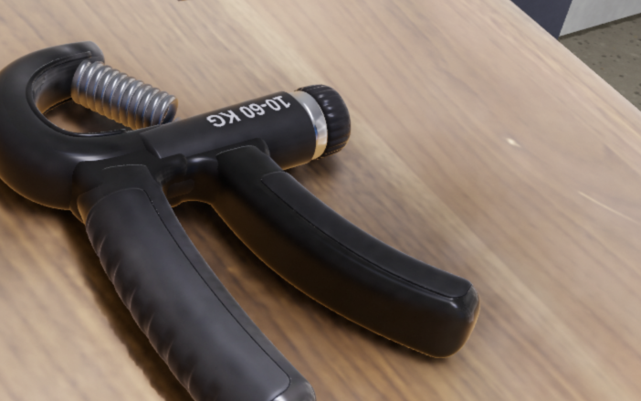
### Distance of the black grip strengthener at (159,296) from the lens? I need it in centimetres.
33.7 centimetres.

### What distance separates the spot at pixel (541,300) from the camera? I need it in centimetres.
39.4 centimetres.

### Which one is deeper in the image, the spot at pixel (395,49) or the spot at pixel (344,299)?
The spot at pixel (395,49).

### Is the spot at pixel (46,70) or is the spot at pixel (512,84) the farther one from the camera?
The spot at pixel (512,84).

### Range to the spot at pixel (505,394)? I need it in centimetres.
36.1 centimetres.

### depth from camera for the spot at pixel (390,159)
I need it in centimetres.
43.2 centimetres.

### Measure how far the spot at pixel (395,49) and the black grip strengthener at (159,296) are from each other. I need it in centimetres.
17.8 centimetres.

